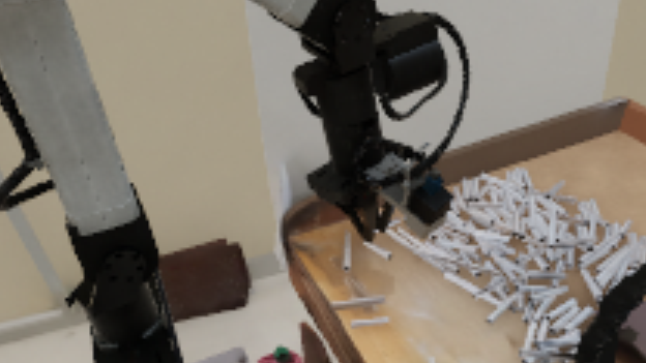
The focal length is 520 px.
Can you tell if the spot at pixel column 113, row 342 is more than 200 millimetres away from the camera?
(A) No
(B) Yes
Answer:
(B)
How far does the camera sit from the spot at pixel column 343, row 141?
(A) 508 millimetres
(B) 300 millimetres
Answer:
(A)
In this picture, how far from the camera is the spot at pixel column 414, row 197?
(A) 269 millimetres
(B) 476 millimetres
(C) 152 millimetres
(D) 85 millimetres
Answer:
(B)
